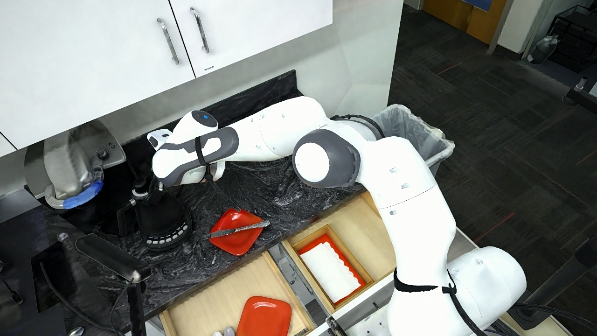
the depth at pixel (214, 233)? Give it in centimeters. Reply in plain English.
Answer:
Depth: 116.8 centimetres.
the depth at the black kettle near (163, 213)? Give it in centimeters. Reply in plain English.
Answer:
Depth: 111.2 centimetres.
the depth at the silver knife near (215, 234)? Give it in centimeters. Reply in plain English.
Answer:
Depth: 116.4 centimetres.
